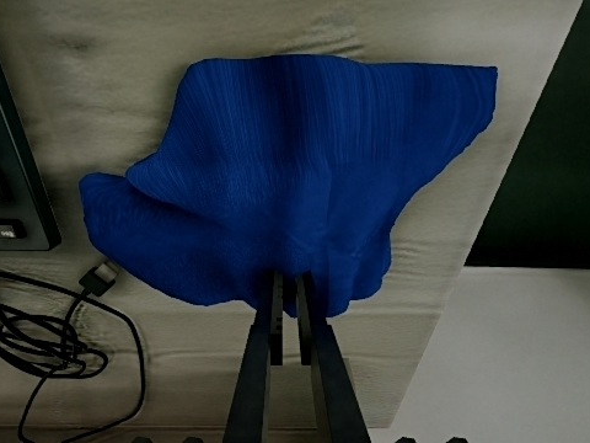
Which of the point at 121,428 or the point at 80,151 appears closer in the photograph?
the point at 80,151

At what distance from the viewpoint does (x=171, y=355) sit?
22.0 centimetres

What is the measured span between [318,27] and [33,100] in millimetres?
140

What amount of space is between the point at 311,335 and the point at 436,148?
0.095 m

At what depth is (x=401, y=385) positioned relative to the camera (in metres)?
0.255

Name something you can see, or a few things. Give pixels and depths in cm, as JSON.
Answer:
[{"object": "blue cloth", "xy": [172, 223], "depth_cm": 11.8}, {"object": "black cable", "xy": [97, 276], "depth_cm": 16.5}]

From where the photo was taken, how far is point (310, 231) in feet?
0.375

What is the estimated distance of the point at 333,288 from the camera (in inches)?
4.97

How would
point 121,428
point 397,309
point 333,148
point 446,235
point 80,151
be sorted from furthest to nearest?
point 121,428 → point 397,309 → point 446,235 → point 80,151 → point 333,148

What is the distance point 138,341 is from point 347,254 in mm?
191

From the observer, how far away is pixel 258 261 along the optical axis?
0.120m

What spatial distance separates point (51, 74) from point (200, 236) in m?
0.103

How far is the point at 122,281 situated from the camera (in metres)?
0.177

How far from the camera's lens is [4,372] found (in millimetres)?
225

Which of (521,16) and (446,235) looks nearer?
(521,16)

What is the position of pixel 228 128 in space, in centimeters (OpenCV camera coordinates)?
(-2.9, -3.9, 10.7)

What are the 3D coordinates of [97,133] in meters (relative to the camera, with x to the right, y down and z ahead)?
(-0.102, -0.045, 0.127)

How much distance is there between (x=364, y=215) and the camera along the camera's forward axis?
0.398 feet
